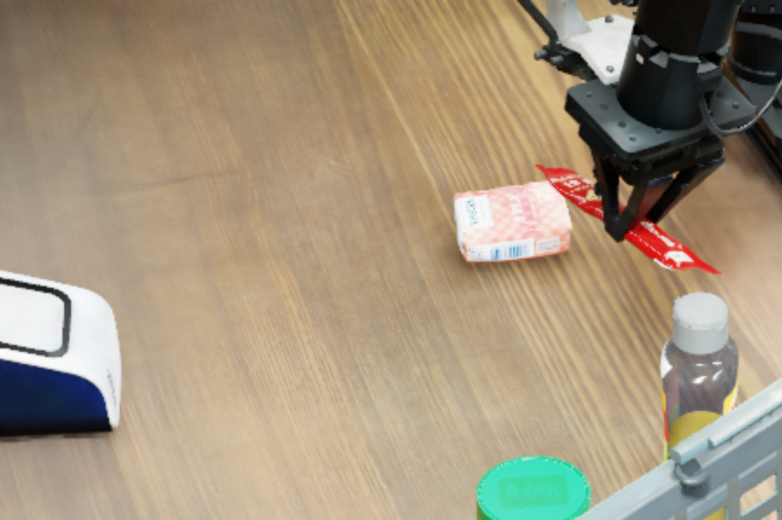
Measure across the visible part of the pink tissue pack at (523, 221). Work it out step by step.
True size ≈ 7.6 cm
Opposite edges: (458, 230), (568, 215)
Size in the image = √((568 − 458)² + (230 − 215)²) = 111 px
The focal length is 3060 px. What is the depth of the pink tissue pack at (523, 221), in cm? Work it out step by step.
Distance from the camera = focal length × true size ÷ size in the image = 3060 × 7.6 ÷ 111 = 209.5 cm
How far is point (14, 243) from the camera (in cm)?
213.3
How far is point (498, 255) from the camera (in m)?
2.087
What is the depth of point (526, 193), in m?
2.112
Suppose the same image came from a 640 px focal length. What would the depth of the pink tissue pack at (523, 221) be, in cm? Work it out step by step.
Distance from the camera = focal length × true size ÷ size in the image = 640 × 7.6 ÷ 111 = 43.8 cm
